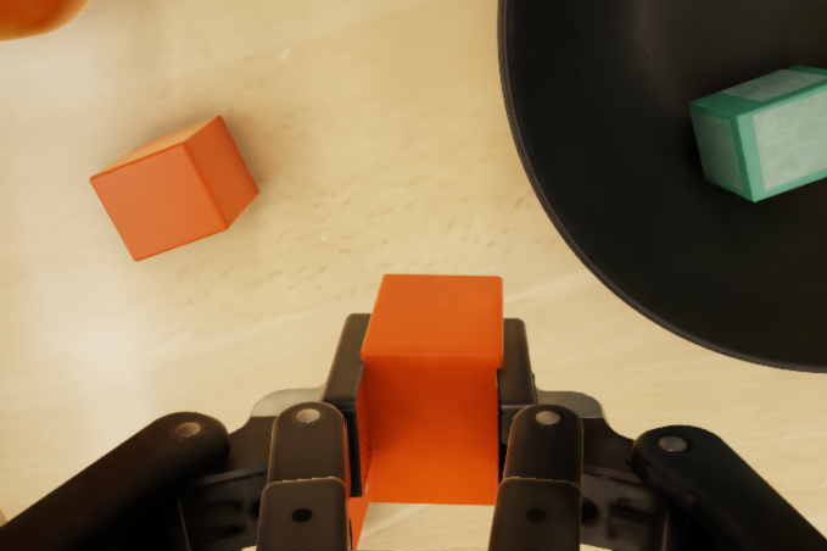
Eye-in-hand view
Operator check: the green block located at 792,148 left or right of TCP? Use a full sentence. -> The green block located at 792,148 is positioned to the gripper's right.
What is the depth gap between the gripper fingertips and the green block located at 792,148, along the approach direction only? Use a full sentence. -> Along the tool axis, the green block located at 792,148 sits beyond the tool tip by 5.0 cm.
